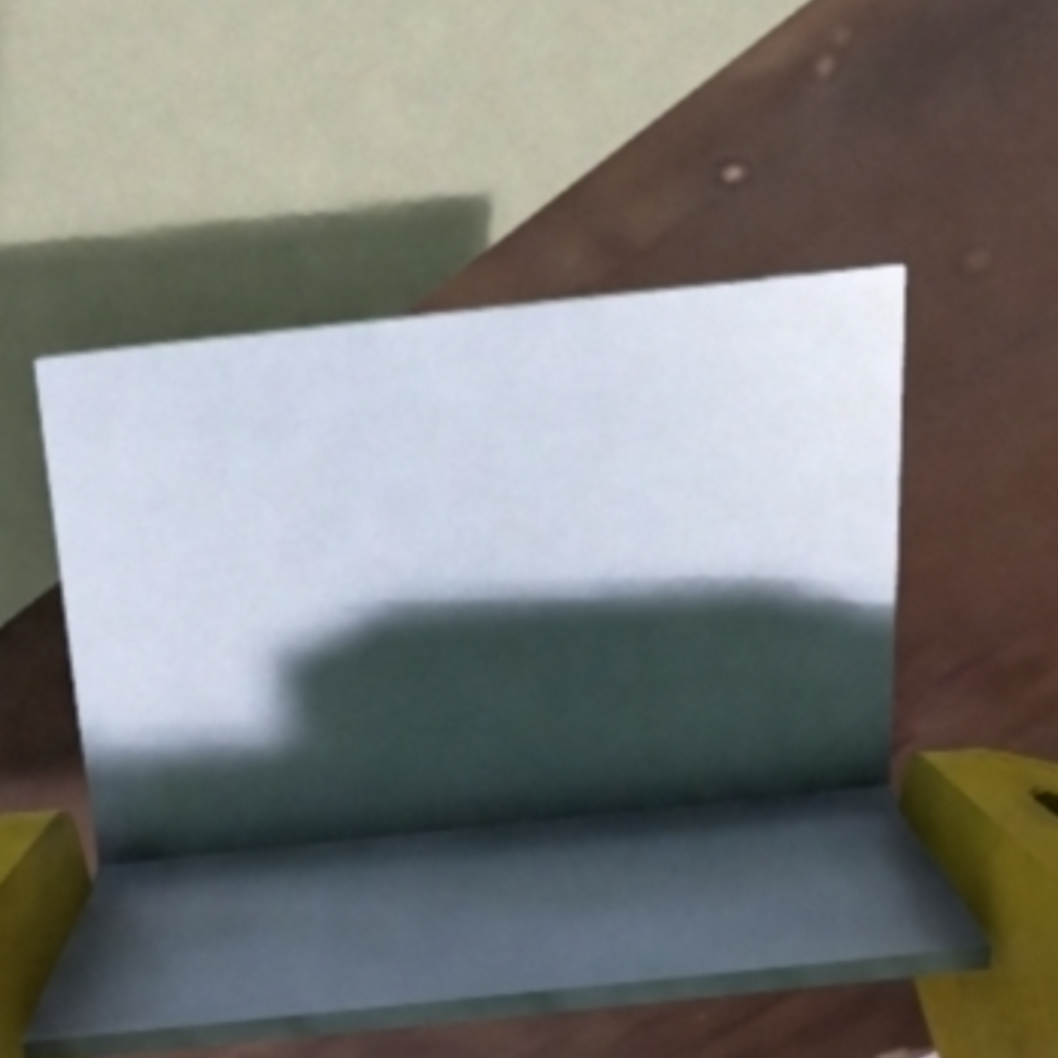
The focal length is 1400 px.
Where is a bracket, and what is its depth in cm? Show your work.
Pixel: (644, 574)
Edges: (79, 702), (893, 620)
Size in pixels = √((893 - 79)² + (702 - 620)²) = 818 px
Actual size ≈ 5.5 cm
Distance = focal length × actual size / size in pixels = 1400 × 5.5 / 818 = 9.4 cm
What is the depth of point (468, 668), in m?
0.095
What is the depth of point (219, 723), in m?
0.096
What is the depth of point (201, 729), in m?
0.096
